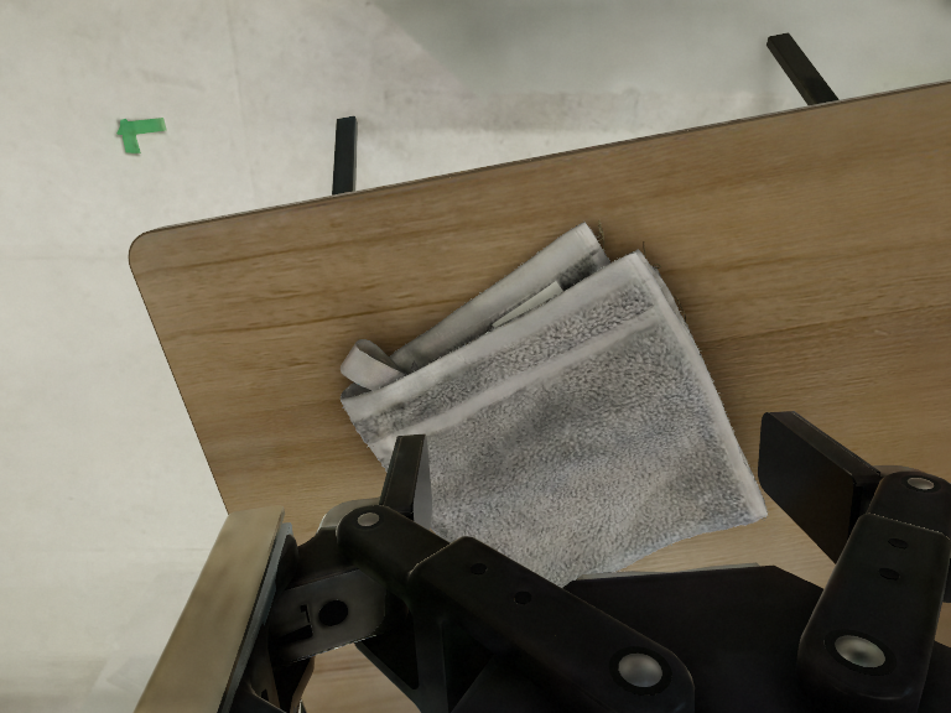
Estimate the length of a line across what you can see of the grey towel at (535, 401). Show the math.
Actual size ≈ 17.5 cm
Opposite edges: (479, 294), (621, 567)
Apparent size = √((621 - 479)² + (567 - 294)²) = 308 px
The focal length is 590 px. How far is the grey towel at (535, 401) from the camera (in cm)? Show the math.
Depth = focal length × actual size / apparent size = 590 × 17.5 / 308 = 33.5 cm
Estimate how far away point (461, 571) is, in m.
0.087
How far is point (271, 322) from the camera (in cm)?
31.4
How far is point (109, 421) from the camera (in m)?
1.131
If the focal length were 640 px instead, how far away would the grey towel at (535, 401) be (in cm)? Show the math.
Depth = focal length × actual size / apparent size = 640 × 17.5 / 308 = 36.4 cm
